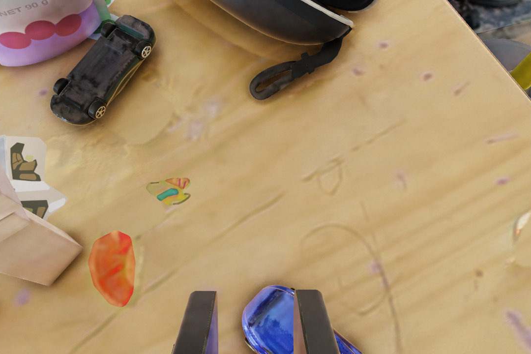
the spot at [492, 296] distance (gripper tips): 17 centimeters
the spot at [444, 290] depth value: 24 centimeters
the spot at [444, 290] left or right of hand: right
